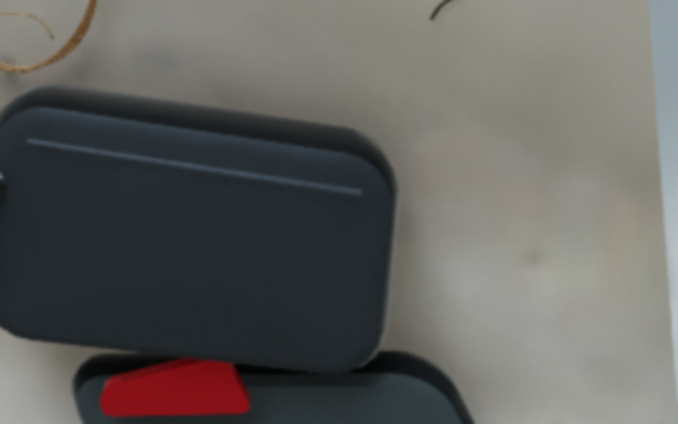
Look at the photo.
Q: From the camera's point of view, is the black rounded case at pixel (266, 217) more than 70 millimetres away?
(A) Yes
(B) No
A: (A) Yes
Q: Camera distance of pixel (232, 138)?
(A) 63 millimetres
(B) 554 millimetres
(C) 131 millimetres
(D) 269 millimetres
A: (C) 131 millimetres
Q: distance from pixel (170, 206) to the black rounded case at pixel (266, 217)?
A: 15 millimetres
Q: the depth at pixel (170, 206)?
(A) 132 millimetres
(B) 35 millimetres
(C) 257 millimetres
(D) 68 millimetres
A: (A) 132 millimetres
